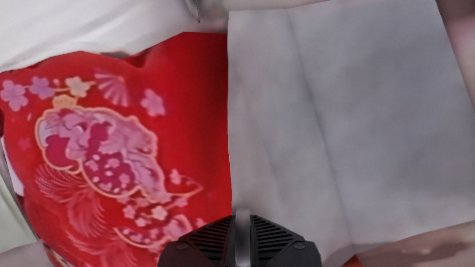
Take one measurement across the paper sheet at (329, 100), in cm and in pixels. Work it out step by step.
Physical size ≈ 20.7 cm
Edge pixels: (303, 6), (372, 248)
Size in the image = √((372 − 303)² + (248 − 6)²) = 252 px
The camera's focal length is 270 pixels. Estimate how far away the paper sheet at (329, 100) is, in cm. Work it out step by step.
Depth = focal length × physical size / size in the image = 270 × 20.7 / 252 = 22.2 cm
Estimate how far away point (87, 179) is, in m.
0.25
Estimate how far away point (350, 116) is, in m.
0.21
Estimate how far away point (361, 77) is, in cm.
20.3
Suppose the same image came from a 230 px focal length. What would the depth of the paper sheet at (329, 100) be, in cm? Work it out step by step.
Depth = focal length × physical size / size in the image = 230 × 20.7 / 252 = 18.9 cm
